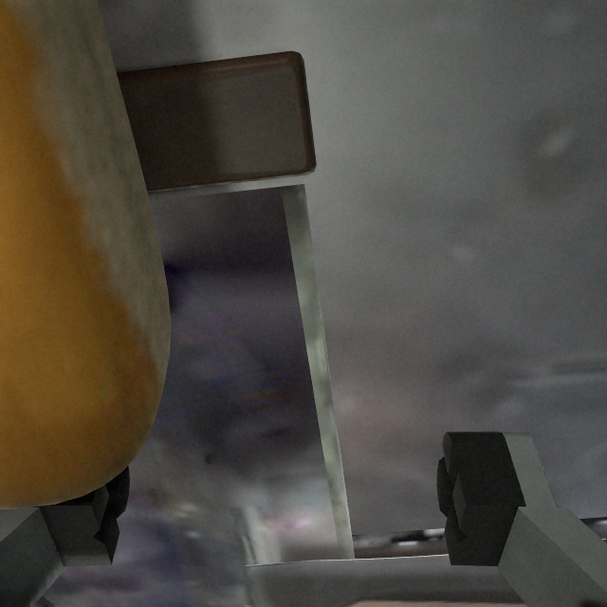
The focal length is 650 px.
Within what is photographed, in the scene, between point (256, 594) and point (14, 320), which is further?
point (256, 594)

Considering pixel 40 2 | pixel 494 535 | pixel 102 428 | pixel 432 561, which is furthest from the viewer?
pixel 432 561

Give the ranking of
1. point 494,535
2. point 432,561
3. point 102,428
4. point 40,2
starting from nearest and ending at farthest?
point 40,2
point 102,428
point 494,535
point 432,561

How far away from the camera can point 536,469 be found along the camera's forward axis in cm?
10.8

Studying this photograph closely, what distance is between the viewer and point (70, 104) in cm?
6.6

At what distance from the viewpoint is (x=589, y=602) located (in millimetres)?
94

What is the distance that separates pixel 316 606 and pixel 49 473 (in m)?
0.123

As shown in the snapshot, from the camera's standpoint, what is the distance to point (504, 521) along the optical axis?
105 mm

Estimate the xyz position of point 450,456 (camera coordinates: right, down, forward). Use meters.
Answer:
(0.026, 0.027, 0.114)

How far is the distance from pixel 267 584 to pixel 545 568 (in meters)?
0.094

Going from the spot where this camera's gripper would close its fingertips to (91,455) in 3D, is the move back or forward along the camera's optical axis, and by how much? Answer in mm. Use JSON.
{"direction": "back", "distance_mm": 39}

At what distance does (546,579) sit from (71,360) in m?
0.079

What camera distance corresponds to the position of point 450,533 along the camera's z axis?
114 millimetres

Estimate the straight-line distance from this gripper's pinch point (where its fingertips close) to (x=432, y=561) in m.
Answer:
0.067

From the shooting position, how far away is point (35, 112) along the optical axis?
0.200 feet

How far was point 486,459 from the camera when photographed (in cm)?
11.0

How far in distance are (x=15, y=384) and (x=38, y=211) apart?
20 millimetres

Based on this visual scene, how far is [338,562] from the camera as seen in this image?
0.547 ft

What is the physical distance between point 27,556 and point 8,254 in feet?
0.204

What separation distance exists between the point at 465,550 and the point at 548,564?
0.049ft

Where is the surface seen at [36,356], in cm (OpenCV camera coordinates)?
(-2.9, 0.6, 7.0)

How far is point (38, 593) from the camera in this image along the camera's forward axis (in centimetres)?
10.9

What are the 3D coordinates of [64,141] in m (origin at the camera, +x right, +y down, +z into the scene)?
(-0.024, -0.016, 0.065)

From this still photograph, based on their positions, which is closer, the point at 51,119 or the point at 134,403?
the point at 51,119

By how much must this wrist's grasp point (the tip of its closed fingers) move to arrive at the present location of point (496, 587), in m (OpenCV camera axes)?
(0.055, 0.048, 0.048)

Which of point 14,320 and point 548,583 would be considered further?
point 548,583

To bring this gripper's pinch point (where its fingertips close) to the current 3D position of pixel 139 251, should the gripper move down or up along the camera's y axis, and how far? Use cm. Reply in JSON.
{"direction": "up", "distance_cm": 3.4}
